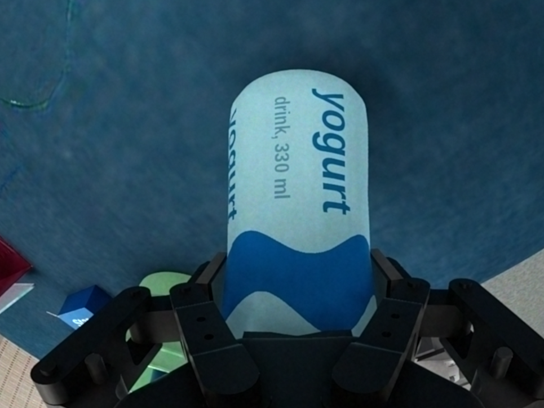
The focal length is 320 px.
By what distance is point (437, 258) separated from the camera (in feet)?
0.961

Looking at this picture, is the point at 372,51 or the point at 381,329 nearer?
the point at 381,329

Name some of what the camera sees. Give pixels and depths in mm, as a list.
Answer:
- desk calendar [0, 260]: 385 mm

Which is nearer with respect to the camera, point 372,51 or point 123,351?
point 123,351

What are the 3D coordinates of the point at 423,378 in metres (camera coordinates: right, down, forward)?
(0.034, 0.041, 0.062)

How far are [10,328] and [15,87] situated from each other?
75.5 centimetres

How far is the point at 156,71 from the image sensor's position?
0.195 meters

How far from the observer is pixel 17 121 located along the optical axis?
0.225 metres

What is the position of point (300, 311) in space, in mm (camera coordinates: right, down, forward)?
(9, 35, 101)

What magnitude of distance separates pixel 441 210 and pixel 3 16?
1.317ft

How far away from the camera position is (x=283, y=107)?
124 millimetres

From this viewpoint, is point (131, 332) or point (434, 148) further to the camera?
point (434, 148)

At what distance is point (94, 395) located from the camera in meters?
0.066

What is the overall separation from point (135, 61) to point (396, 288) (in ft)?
0.668

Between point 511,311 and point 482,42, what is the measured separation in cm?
17.3

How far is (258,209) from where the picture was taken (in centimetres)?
11.8

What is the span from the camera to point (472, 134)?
0.670ft

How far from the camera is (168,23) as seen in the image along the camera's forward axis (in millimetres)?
174
